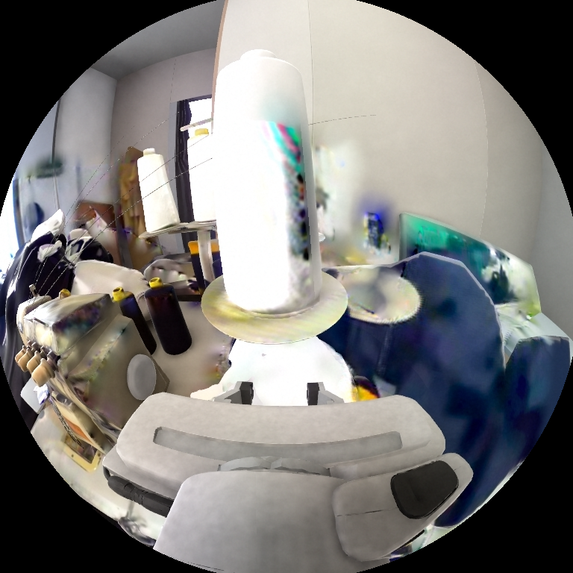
d(the surface at [315, 388], the surface at [145, 383]): 27.0 cm
the surface at [238, 410] depth (from camera): 11.4 cm
the surface at [263, 158] depth value: 10.0 cm
